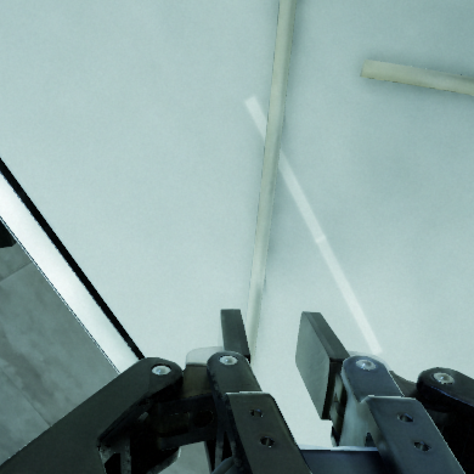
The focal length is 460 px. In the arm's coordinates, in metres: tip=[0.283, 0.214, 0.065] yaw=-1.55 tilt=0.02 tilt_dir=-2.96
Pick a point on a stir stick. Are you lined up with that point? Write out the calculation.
Stir stick: pixel (289, 17)
Spot straight below the gripper: (249, 287)
Gap right in the image: about 0.005 m
Gap up in the image: about 0.112 m
Image right, in the arm's axes = (cos(yaw), sin(yaw)) = (cos(-1.55), sin(-1.55)) = (0.021, -1.000)
Image up, in the arm's axes = (-sin(yaw), cos(yaw)) = (1.000, 0.021)
Move = gap right * image right + gap up * image up = 0.005 * (0.021, -1.000) + 0.112 * (1.000, 0.021) = (0.112, -0.003) m
New position = tip + move = (0.283, 0.214) + (0.112, -0.003) = (0.395, 0.211) m
Length of the move = sqrt(0.112^2 + (-0.003)^2) = 0.112 m
Lined up (within 0.02 m)? 0.112 >= 0.02, so no
